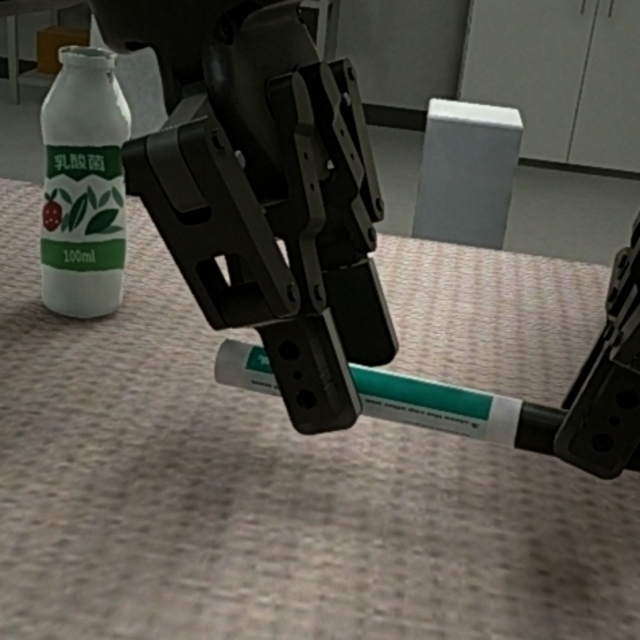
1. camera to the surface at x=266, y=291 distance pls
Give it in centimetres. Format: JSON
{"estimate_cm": 26.8}
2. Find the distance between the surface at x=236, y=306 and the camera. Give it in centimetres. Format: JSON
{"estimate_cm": 27.4}
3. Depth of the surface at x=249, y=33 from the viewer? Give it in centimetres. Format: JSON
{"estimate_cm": 28.5}
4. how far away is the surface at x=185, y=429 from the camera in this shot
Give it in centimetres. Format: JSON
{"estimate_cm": 37.5}
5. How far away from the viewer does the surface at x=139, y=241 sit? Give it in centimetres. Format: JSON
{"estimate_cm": 56.1}
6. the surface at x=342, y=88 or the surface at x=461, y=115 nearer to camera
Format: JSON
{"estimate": "surface at x=342, y=88"}
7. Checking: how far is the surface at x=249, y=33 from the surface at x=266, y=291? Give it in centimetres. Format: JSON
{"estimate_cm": 7.6}
